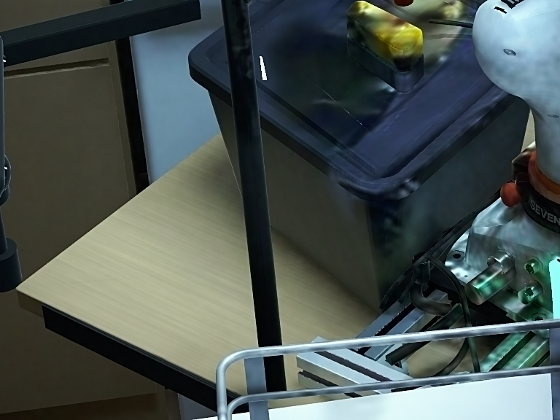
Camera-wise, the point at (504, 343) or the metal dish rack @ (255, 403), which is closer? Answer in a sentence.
I'd say the metal dish rack @ (255, 403).
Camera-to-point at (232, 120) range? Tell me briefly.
Close to 2.47 metres.
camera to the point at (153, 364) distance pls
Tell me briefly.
Estimated at 2.39 metres.
